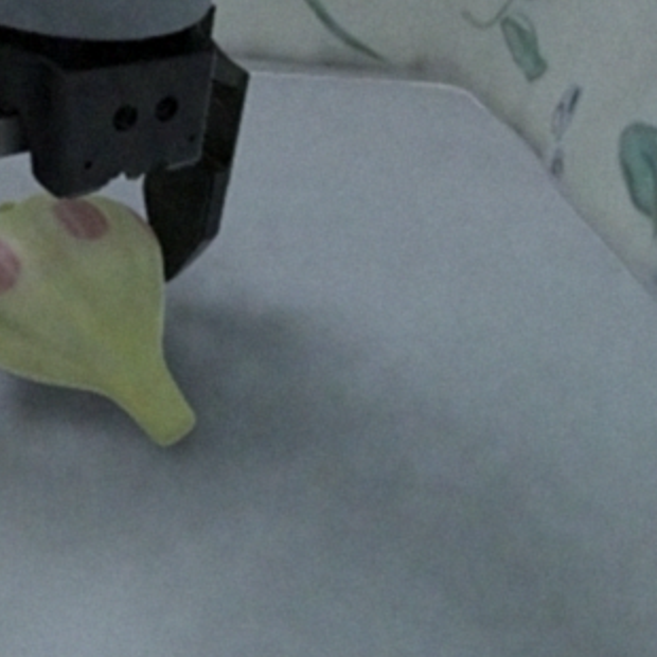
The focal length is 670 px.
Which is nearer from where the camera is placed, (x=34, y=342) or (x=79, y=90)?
(x=79, y=90)

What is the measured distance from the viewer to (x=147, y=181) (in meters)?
0.220

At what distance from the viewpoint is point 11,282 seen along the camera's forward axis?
17.4 cm

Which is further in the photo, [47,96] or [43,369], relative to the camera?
[43,369]

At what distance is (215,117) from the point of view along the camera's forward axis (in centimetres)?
19.7

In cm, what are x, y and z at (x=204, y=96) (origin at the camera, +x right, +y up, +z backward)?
(-2.7, 5.0, -14.9)

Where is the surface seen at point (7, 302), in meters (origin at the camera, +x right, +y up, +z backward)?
(-0.081, 0.007, -0.175)

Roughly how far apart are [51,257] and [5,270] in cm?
1.1

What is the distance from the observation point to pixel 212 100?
0.194 meters

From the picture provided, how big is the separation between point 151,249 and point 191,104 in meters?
0.062

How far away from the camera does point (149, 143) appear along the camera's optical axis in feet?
0.478

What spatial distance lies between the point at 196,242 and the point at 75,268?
0.155 ft

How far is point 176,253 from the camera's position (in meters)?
0.226

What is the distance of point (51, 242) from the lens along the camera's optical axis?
0.179m

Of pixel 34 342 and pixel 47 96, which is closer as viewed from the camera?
pixel 47 96

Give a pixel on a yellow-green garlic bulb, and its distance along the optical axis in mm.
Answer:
[96, 276], 182 mm

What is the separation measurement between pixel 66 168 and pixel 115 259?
52 millimetres

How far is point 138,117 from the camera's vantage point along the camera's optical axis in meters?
0.139
